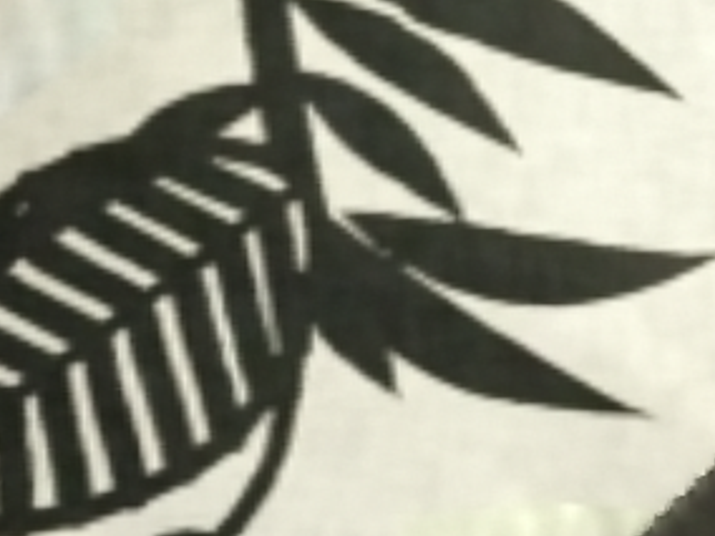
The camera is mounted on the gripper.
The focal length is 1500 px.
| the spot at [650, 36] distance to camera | 0.11 metres. |
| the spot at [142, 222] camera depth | 0.11 metres. |
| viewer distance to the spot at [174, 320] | 0.11 metres. |
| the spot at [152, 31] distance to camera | 0.11 metres. |
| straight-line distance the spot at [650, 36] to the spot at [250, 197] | 0.03 metres. |
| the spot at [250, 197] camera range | 0.11 metres. |
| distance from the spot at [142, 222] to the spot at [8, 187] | 0.01 metres. |
